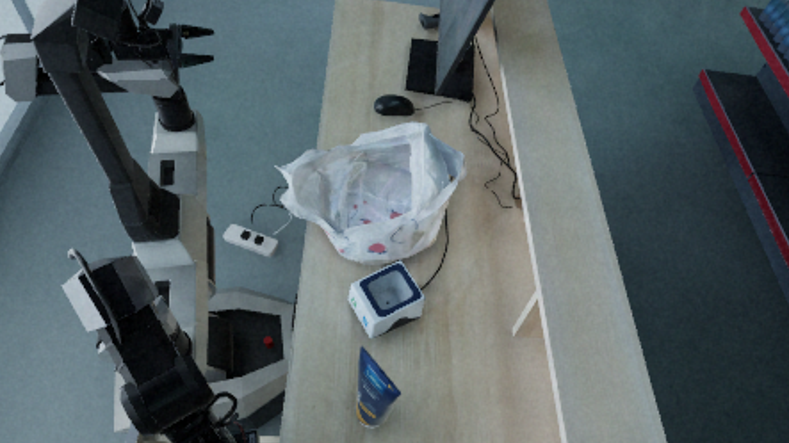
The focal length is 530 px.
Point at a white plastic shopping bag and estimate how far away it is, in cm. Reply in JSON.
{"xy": [392, 207], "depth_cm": 114.5}
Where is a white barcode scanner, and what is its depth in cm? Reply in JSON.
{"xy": [390, 305], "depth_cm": 94.6}
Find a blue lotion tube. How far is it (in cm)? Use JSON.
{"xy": [371, 406], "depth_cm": 80.2}
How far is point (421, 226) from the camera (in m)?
1.03
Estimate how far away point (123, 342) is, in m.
0.56
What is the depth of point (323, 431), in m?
0.87
